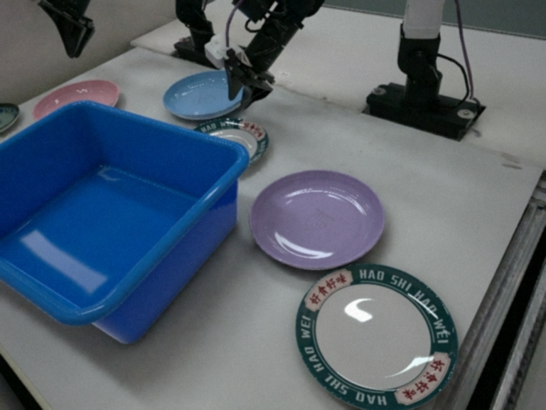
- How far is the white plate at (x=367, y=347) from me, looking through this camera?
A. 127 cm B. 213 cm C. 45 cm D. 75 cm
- C. 45 cm
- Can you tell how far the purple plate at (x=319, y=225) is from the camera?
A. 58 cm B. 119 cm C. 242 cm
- A. 58 cm
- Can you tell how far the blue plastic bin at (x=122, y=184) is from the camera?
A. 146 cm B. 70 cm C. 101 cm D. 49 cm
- B. 70 cm
